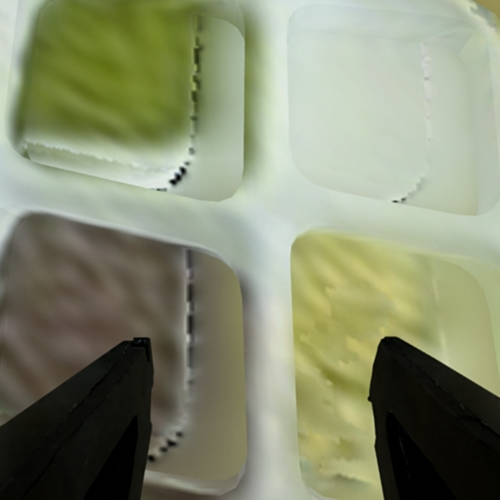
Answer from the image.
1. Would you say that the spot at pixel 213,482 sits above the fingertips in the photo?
No.
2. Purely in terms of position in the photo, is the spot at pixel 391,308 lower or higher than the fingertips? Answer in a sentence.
The spot at pixel 391,308 is higher in the photo.
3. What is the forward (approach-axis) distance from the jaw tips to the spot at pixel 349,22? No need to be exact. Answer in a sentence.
To be level with the spot at pixel 349,22, the gripper must still advance 0.09 m.
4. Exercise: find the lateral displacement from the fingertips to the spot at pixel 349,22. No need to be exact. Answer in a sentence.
The lateral shift required before the jaws line up with the spot at pixel 349,22 is 0.03 m right.
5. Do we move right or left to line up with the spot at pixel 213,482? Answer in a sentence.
The spot at pixel 213,482 is positioned to the gripper's left.
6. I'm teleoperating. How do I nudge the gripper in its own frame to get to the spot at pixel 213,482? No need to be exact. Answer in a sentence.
The TCP reaches the spot at pixel 213,482 after a tool-frame translation of 0.01 m left, 0.05 m down and 0.01 m forward.
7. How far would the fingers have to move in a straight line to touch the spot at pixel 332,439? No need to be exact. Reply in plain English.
Straight-line range from the fingertips to the spot at pixel 332,439: 0.05 m.
